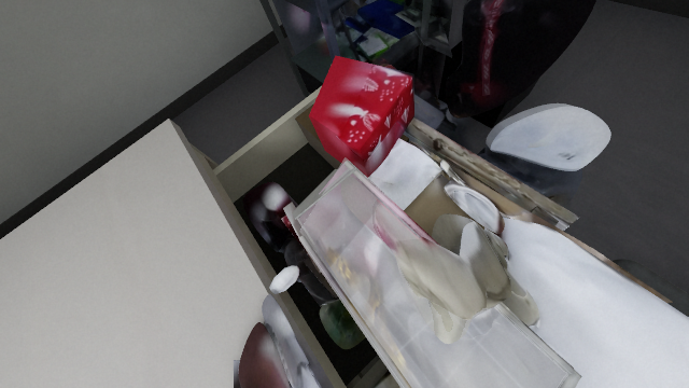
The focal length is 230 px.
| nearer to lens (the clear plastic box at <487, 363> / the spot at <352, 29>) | the clear plastic box at <487, 363> |
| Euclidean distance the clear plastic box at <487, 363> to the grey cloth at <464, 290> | 0.045 m |
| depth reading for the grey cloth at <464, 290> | 0.152 m |
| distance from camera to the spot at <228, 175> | 0.427 m |
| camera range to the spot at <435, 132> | 0.351 m |
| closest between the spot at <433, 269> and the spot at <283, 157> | the spot at <433, 269> |
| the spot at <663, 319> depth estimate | 0.163 m |
